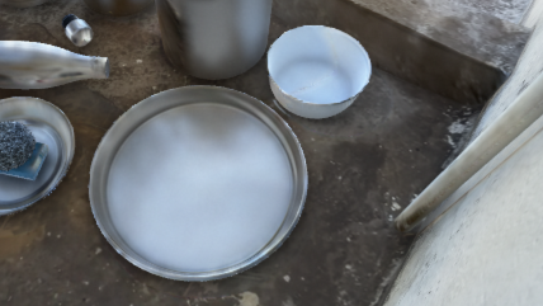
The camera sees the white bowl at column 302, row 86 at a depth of 0.689 meters.
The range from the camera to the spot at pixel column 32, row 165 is 0.550 meters.
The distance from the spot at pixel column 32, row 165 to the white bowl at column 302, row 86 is 0.398 meters.
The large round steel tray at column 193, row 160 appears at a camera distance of 0.613 meters.
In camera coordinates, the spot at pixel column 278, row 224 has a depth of 0.578 meters.
